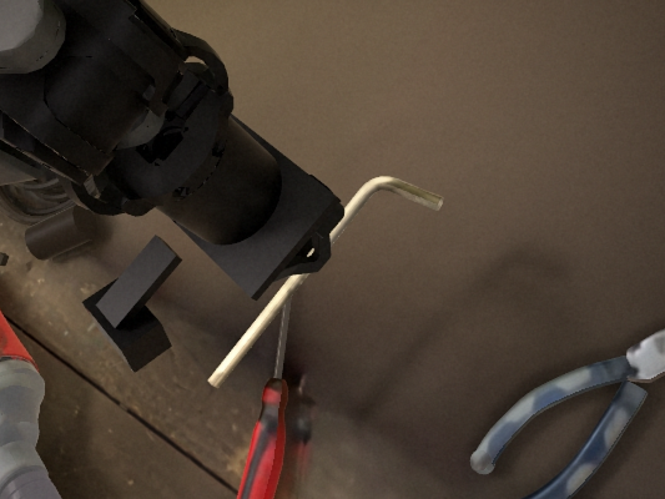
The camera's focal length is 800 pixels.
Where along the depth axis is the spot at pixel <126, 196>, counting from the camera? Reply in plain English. Around 35.2 cm.
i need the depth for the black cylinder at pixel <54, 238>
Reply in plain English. The depth is 69.4 cm.
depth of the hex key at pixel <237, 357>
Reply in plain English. Its depth is about 50.2 cm.
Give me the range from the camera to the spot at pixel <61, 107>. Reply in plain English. 29.4 cm from the camera.
